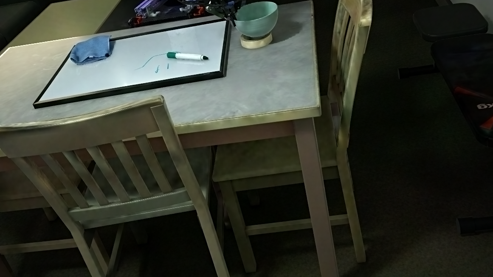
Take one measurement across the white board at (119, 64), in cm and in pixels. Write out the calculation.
True size: about 58.7 cm
Edges: (52, 76), (227, 47)
Size in the image = sqrt((227 - 52)^2 + (76 - 47)^2) = 177 px
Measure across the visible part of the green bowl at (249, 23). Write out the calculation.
True size: about 13.3 cm
Edges: (234, 22), (277, 17)
Size in the image = sqrt((277 - 234)^2 + (22 - 17)^2) = 43 px
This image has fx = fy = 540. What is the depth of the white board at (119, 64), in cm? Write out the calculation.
Depth = focal length * true size / size in the image = 540 * 58.7 / 177 = 179.1 cm
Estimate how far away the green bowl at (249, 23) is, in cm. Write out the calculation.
Depth = focal length * true size / size in the image = 540 * 13.3 / 43 = 167.0 cm
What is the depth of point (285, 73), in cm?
153.4
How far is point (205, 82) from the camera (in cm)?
157.4
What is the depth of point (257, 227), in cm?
183.3
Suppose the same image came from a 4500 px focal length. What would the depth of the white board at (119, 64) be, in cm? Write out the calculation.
Depth = focal length * true size / size in the image = 4500 * 58.7 / 177 = 1492.4 cm
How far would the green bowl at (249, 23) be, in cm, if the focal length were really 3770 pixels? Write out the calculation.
Depth = focal length * true size / size in the image = 3770 * 13.3 / 43 = 1166.1 cm
